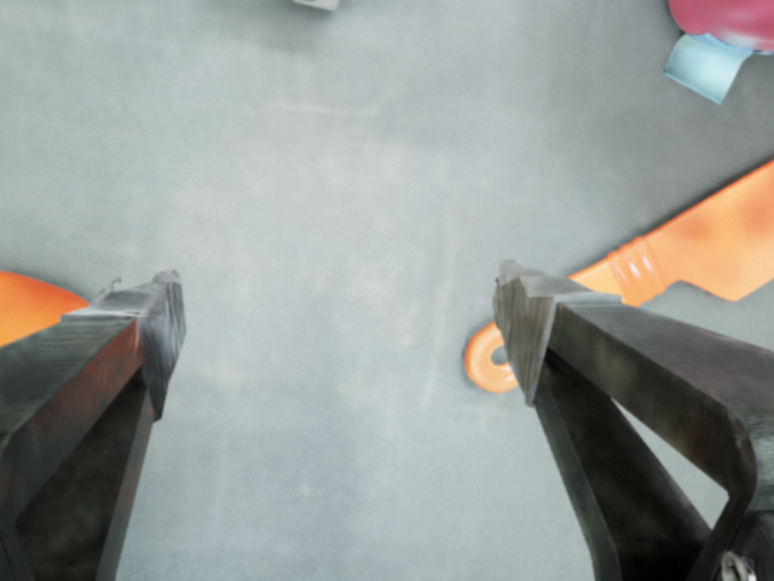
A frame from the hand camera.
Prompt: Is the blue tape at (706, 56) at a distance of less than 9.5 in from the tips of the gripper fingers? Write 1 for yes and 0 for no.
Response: 1

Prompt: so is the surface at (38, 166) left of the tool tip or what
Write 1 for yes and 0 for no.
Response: 1

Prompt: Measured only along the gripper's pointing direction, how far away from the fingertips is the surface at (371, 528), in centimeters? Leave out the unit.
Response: 4.1

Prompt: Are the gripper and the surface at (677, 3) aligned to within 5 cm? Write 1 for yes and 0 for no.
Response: 0

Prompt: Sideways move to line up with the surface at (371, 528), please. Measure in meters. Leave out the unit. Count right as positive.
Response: 0.015

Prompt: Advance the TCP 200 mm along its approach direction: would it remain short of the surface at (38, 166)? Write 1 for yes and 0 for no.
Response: 0

